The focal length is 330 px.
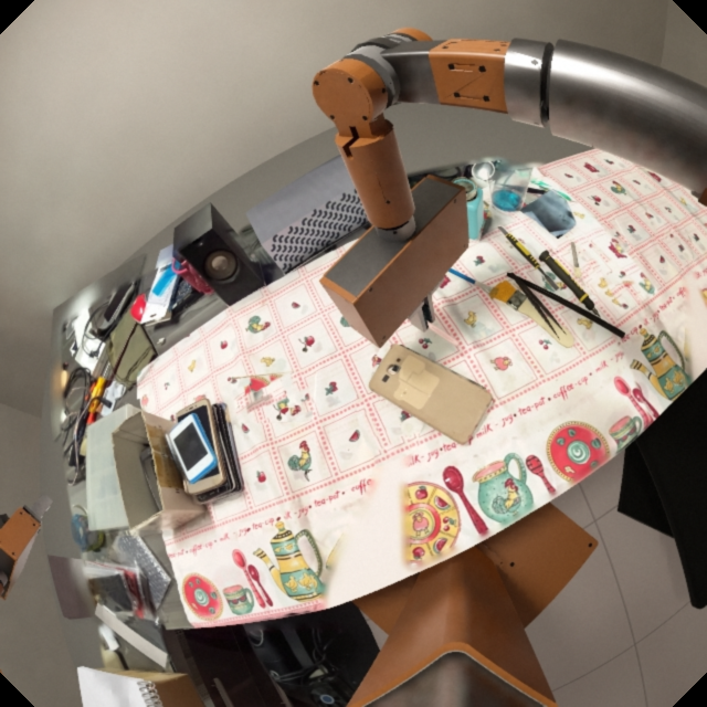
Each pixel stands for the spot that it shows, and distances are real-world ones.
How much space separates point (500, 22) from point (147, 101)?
1197 mm

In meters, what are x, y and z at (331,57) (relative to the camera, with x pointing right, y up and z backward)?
(-0.065, 0.889, -0.703)

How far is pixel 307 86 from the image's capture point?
76.8 cm

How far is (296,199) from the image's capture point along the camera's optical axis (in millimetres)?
535

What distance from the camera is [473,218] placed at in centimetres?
45.0

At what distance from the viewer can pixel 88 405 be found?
2.096ft

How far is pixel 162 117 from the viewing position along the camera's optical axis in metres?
0.677

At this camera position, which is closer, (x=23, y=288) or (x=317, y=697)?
(x=317, y=697)

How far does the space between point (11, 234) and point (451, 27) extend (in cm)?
168.5

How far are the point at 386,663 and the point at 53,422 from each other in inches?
42.13

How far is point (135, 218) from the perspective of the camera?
910mm

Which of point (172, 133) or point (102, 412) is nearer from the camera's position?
point (102, 412)

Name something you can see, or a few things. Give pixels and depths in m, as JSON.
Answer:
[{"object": "grey box", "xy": [334, 201], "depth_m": 0.512}, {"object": "gold phone back cover", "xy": [414, 381], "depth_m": 0.430}, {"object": "black speaker", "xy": [209, 240], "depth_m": 0.466}, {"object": "open cardboard box", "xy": [139, 440], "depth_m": 0.509}]

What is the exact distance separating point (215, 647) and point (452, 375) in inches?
29.70

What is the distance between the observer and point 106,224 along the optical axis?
86.9 cm

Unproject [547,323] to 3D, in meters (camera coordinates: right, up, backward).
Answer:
(0.271, 0.042, -0.402)

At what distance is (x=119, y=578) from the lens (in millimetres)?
391

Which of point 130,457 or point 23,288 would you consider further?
point 23,288
